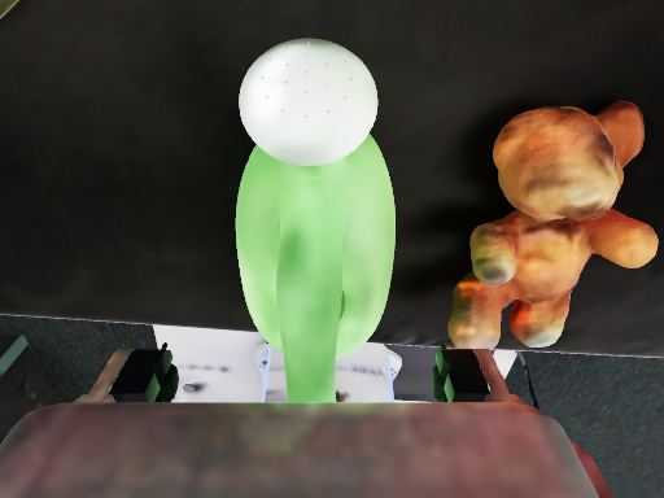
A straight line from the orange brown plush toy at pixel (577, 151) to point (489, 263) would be 6.0 cm long.
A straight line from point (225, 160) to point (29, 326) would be 118.5 cm long.
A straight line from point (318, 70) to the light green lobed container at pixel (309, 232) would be 4.4 cm long.
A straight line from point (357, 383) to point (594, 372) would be 110.7 cm long.
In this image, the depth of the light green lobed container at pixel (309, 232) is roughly 11.5 cm.
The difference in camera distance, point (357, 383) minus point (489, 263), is 21.9 cm.
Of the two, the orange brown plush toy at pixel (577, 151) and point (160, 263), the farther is point (160, 263).
